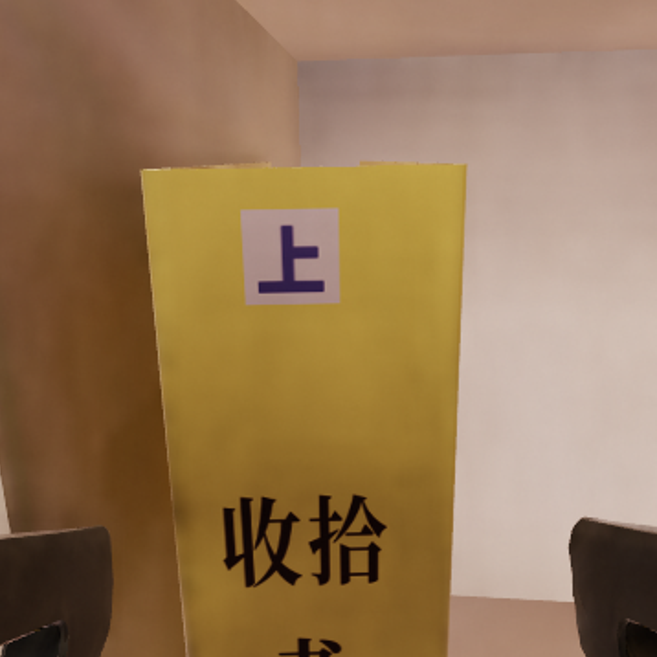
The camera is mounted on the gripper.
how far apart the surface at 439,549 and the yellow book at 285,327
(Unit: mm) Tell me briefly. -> Close to 36 mm.
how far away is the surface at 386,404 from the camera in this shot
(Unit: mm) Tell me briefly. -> I'd estimate 74 mm.
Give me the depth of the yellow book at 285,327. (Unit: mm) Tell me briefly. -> Maybe 71 mm.
